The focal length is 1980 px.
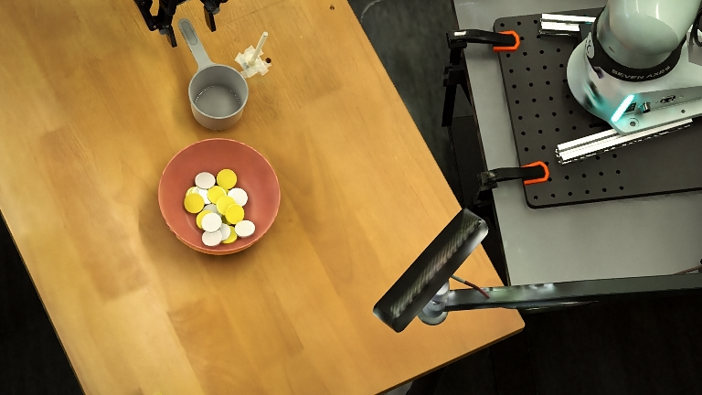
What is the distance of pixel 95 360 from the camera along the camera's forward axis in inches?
107.01

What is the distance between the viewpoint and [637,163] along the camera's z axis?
2878 mm

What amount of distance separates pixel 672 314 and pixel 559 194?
86.0 centimetres

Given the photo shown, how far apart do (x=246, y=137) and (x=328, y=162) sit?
0.408 ft

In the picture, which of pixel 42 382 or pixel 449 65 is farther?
pixel 42 382

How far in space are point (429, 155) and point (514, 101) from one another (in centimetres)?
15.0

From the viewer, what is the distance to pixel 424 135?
12.192ft

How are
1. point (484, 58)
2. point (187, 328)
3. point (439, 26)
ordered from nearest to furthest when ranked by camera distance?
1. point (187, 328)
2. point (484, 58)
3. point (439, 26)

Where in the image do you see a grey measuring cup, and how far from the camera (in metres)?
(230, 91), 2.885 metres

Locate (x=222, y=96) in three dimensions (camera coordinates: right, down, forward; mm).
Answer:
(-187, -147, 2881)

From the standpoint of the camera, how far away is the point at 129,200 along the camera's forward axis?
281.0 centimetres

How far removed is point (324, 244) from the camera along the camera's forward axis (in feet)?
9.230

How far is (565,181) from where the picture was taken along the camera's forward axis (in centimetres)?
286.0

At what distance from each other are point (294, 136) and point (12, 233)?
42.9 cm

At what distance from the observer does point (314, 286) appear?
2.789 m

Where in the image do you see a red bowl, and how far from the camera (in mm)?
(207, 154), 2813 mm

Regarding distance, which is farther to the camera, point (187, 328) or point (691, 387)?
point (691, 387)

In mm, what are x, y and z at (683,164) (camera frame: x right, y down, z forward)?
(484, -49, 2882)

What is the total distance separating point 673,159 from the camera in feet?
9.462
